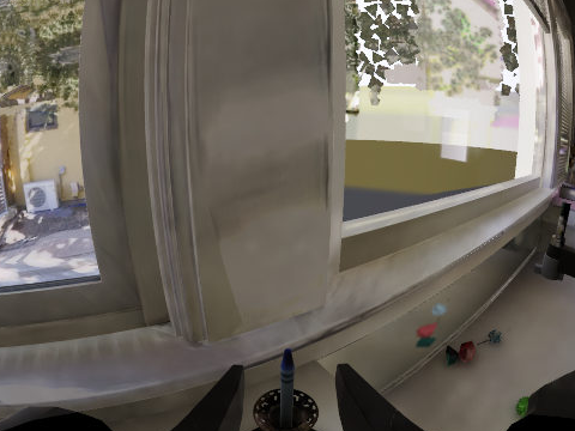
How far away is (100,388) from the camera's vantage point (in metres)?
0.18

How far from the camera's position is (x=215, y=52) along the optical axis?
191 millimetres

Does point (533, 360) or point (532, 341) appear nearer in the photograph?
point (533, 360)

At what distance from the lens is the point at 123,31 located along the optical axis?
0.619 ft

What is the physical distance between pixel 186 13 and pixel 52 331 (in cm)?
30.1

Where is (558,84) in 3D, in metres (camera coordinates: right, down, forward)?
(1.107, -0.504, 0.802)

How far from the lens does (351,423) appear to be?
85 millimetres

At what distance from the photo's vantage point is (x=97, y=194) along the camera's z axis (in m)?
0.22

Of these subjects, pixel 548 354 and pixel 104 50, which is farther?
pixel 548 354

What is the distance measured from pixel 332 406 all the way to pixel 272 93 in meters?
0.29

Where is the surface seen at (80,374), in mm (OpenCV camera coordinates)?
(-169, 135, 189)

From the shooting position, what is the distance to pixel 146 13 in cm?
19.3

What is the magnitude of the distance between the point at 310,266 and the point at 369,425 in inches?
8.68

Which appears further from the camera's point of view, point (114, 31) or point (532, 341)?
point (532, 341)

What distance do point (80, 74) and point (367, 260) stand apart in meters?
0.40

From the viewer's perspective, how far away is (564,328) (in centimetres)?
54.9

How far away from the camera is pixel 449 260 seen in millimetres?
406
